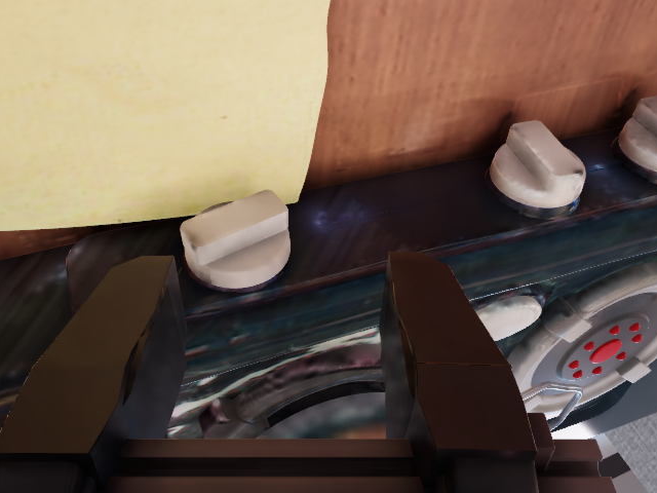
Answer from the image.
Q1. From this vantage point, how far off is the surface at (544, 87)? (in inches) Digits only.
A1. 7.8

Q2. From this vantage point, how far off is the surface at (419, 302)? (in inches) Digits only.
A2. 4.3

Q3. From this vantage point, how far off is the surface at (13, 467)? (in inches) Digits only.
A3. 3.3

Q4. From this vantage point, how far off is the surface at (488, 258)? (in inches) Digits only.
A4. 6.9

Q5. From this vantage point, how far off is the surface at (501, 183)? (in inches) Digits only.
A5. 7.2

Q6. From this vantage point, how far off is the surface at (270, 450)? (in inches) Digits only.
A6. 3.7

